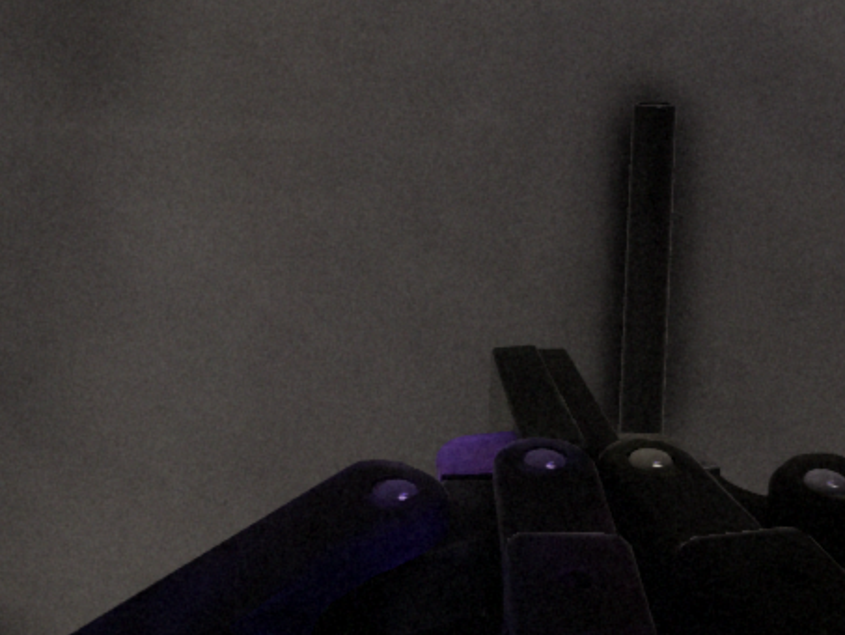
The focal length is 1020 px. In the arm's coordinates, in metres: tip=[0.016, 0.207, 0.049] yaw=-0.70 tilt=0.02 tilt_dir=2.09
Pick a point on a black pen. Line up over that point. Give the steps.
Black pen: pixel (659, 165)
Going straight down, the gripper lands at: (468, 260)
Offset right in the picture ≈ 0.041 m
Offset up in the picture ≈ 0.024 m
Picture right, in the arm's axes = (cos(yaw), sin(yaw)) = (cos(-0.70), sin(-0.70)) = (0.765, -0.644)
Picture up, in the arm's axes = (-sin(yaw), cos(yaw)) = (0.644, 0.765)
Move = offset right × picture right + offset up × picture up = 0.041 × (0.765, -0.644) + 0.024 × (0.644, 0.765) = (0.047, -0.008) m
Target = tip + move = (0.016, 0.207) + (0.047, -0.008) = (0.063, 0.199) m
Distance to move = √(0.047² + (-0.008)²) = 0.048 m
Already lined up (within 0.02 m)? 0.048 ≥ 0.02, so no
